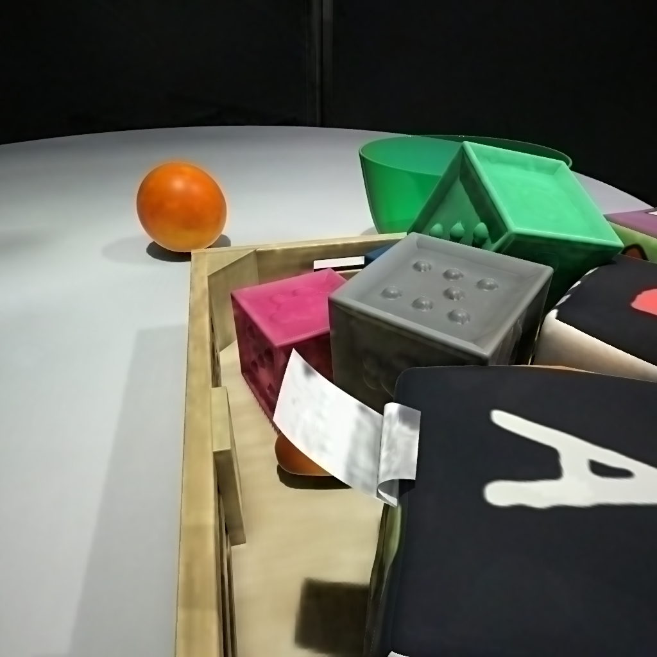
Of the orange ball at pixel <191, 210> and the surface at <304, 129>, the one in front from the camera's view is the orange ball at pixel <191, 210>.
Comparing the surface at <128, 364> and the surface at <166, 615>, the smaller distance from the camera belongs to the surface at <166, 615>.
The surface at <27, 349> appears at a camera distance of 27 cm.
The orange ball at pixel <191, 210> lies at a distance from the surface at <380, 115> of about 89 cm.
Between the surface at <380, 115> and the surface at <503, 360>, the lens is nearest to the surface at <503, 360>.
